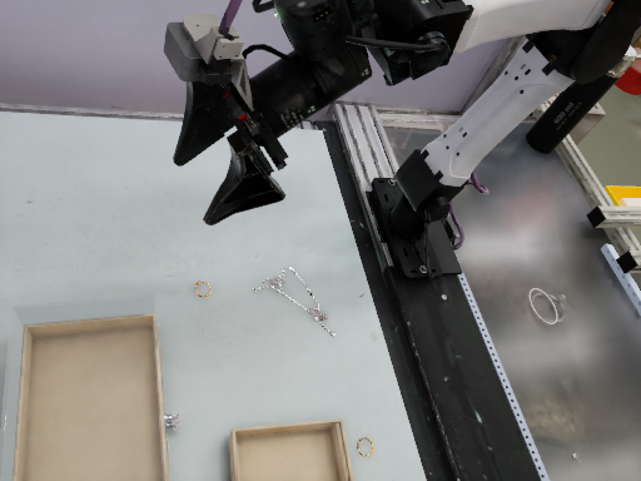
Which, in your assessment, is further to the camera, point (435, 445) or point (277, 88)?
point (435, 445)

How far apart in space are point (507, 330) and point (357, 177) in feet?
1.172

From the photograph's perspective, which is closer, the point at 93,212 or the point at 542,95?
the point at 542,95

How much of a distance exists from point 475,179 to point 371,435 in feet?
1.272

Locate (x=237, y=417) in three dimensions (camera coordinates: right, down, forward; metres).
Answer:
(-0.099, 0.210, 0.592)

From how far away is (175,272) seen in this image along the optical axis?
67.8 centimetres

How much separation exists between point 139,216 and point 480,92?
2.365 ft

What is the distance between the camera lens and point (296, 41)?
15.69 inches

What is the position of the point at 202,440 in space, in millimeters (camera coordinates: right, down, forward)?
(-134, 227, 567)

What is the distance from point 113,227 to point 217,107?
30.2cm

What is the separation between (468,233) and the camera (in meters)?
0.880

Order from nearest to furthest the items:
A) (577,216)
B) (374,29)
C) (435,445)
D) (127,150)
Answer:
(374,29), (435,445), (127,150), (577,216)

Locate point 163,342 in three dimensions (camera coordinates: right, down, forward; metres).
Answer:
(-0.195, 0.126, 0.618)

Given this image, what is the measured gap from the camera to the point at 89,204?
700mm

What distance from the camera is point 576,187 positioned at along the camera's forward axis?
3.440 feet

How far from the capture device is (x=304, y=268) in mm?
740

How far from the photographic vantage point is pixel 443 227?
854 millimetres

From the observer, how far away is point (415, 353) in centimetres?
71.8

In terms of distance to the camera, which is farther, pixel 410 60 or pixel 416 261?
pixel 416 261

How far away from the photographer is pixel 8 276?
61.2 centimetres

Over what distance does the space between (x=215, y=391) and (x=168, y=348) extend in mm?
79

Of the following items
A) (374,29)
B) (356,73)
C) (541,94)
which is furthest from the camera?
(541,94)

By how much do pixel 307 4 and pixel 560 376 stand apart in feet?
2.178
